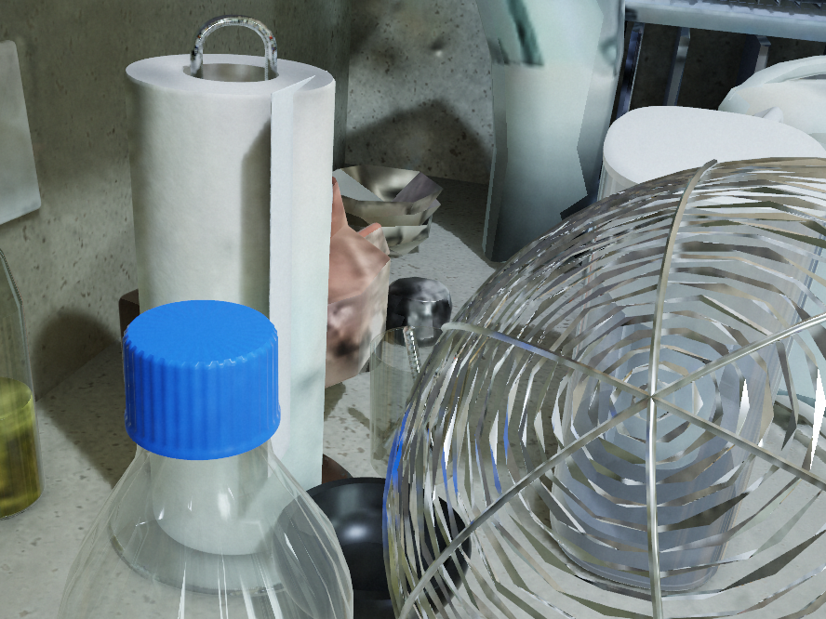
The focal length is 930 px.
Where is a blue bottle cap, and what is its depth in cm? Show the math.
Position in the image: (231, 391)
Edges: (124, 382), (278, 378)
Apparent span = √((278 - 124)² + (382 - 378)²) = 154 px
True span ≈ 3.6 cm
Distance from the camera = focal length · true span / apparent span = 930 · 3.6 / 154 = 21.7 cm
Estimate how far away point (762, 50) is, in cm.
95.1
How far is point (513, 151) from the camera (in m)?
0.947
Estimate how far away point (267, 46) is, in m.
0.477
